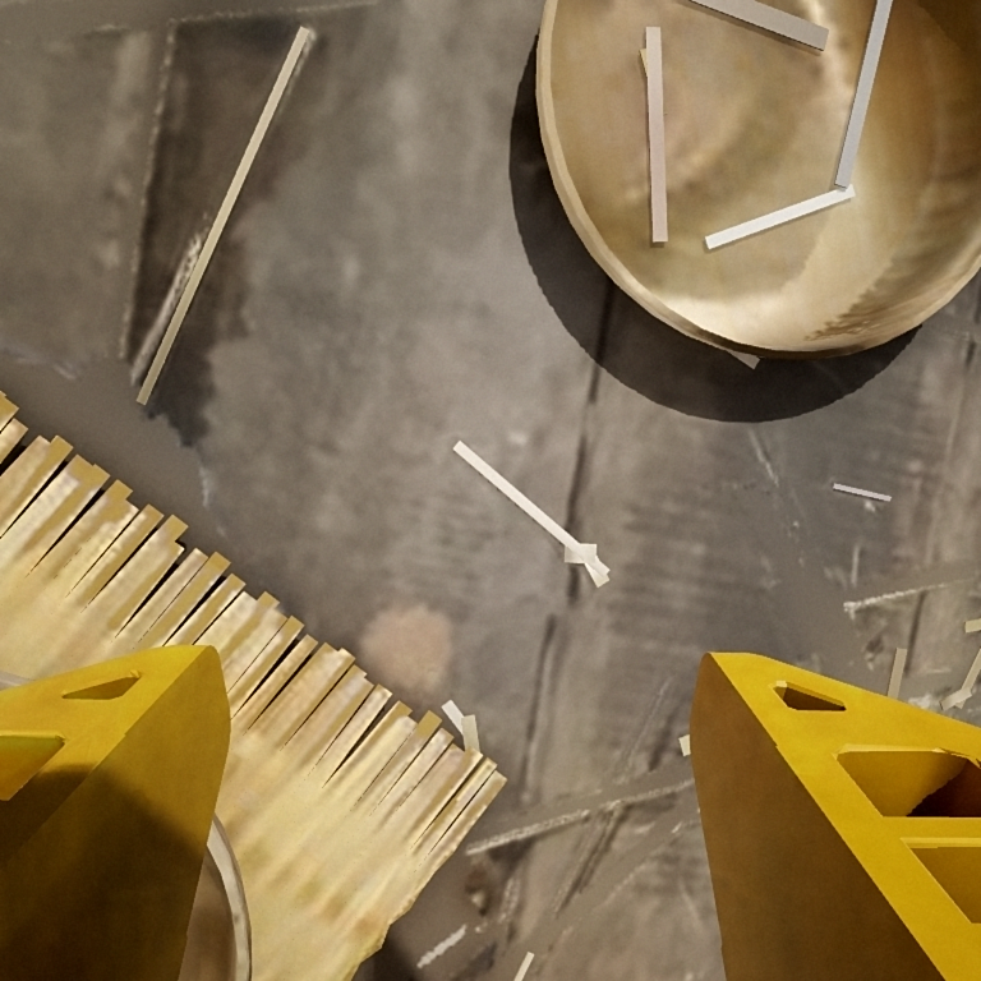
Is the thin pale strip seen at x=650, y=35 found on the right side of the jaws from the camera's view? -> yes
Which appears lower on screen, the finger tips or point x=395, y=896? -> point x=395, y=896
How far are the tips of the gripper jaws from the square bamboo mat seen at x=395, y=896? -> 20.6 centimeters
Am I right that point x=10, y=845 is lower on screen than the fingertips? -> yes
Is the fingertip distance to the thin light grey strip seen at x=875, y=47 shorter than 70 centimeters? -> yes
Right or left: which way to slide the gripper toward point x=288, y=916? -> left
